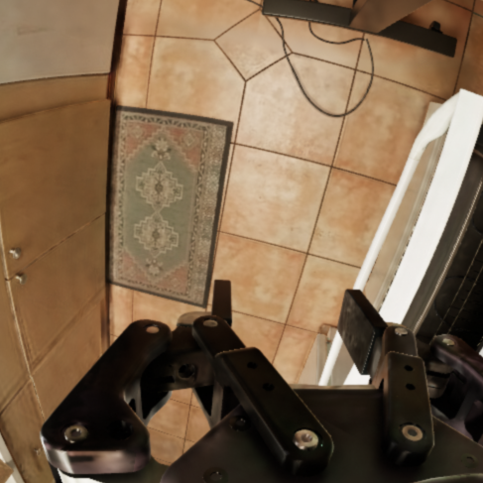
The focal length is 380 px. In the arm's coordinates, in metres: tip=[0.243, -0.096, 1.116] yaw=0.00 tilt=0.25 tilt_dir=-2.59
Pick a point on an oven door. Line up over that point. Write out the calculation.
Oven door: at (453, 185)
Spot straight below the gripper: (310, 110)
Offset right in the image ~ 0.223 m
Offset up in the image ~ -0.005 m
Image right, in the arm's axes = (cos(yaw), sin(yaw)) = (cos(0.00), sin(0.00)) = (1.000, 0.000)
Image up, in the arm's axes = (-sin(yaw), cos(yaw)) = (0.000, 1.000)
Move = offset right * image right + offset up * image up = 0.223 * (1.000, 0.000) + (-0.005) * (0.000, 1.000) = (0.223, -0.005) m
New position = tip + move = (0.243, -0.096) + (0.223, -0.005) = (0.466, -0.101) m
Length of the move = sqrt(0.223**2 + (-0.005)**2) = 0.223 m
Lined up already (within 0.02 m)? 0.223 >= 0.02, so no
